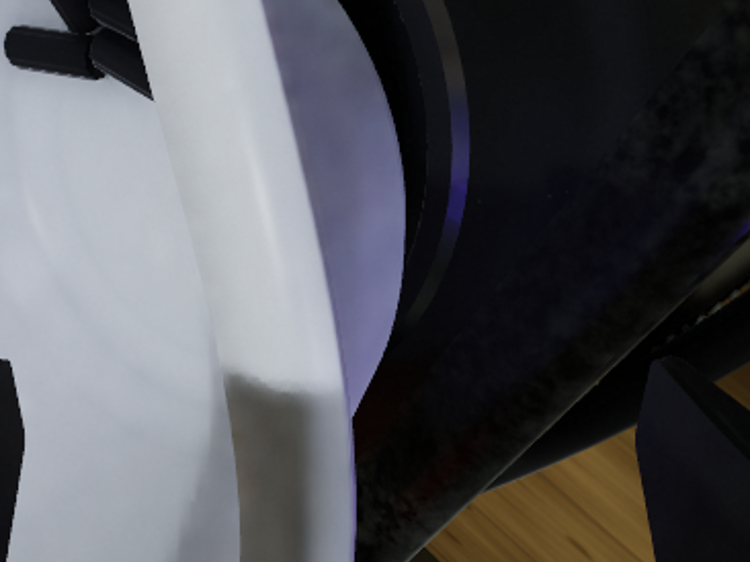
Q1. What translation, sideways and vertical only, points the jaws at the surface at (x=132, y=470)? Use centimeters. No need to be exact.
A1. left by 7; down by 13

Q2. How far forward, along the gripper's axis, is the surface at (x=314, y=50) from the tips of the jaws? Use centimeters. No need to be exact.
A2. 8

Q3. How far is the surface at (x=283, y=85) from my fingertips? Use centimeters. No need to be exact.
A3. 4

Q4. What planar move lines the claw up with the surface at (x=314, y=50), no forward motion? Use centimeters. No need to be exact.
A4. left by 0; up by 3

